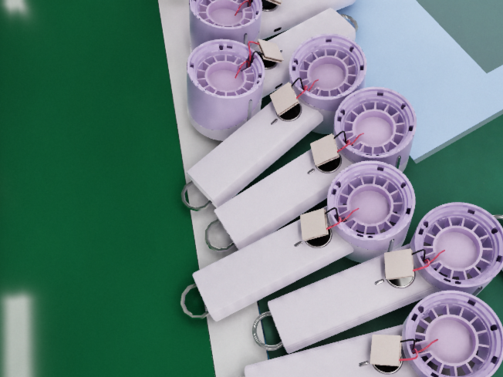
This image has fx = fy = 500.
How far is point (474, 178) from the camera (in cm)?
44.3
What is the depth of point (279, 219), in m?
0.398
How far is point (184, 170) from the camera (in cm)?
44.3
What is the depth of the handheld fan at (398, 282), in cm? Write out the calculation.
Actual span ~ 18.0 cm
Edges: (284, 347), (501, 225)
Span in pixels = sqrt((501 - 284)**2 + (347 - 225)**2) = 249 px
Distance = focal length * actual span / span in pixels = 500 * 18.0 / 249 = 36.1 cm
